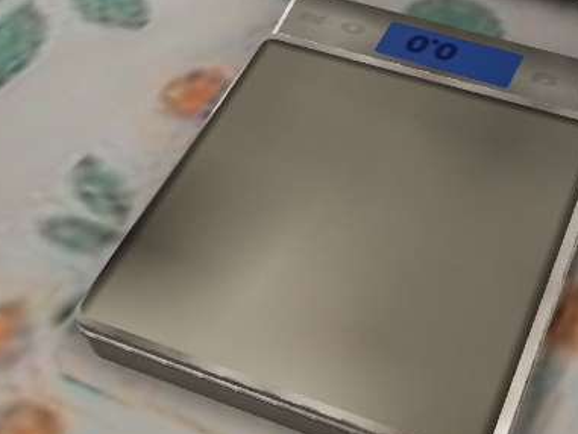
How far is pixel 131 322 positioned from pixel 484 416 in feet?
0.267

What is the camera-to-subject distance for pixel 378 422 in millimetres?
178

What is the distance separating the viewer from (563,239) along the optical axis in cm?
19.8

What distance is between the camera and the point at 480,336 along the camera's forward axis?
7.34 inches

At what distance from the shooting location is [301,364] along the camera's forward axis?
7.36 inches

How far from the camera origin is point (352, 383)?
0.601ft

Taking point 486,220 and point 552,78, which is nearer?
point 486,220

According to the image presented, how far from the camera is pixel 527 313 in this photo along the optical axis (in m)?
0.188

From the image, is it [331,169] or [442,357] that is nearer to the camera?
[442,357]

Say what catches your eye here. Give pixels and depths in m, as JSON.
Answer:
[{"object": "digital scale", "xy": [425, 316], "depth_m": 0.190}]

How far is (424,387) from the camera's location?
181 mm

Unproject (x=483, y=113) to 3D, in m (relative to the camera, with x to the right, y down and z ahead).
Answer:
(0.051, -0.027, 0.221)

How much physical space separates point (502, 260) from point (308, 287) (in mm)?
46

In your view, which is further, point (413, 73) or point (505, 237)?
point (413, 73)

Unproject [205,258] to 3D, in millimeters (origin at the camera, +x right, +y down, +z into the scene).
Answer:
(-20, 10, 204)

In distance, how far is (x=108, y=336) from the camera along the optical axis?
19.6 cm

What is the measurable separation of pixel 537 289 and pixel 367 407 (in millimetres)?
48

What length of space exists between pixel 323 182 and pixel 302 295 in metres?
0.032
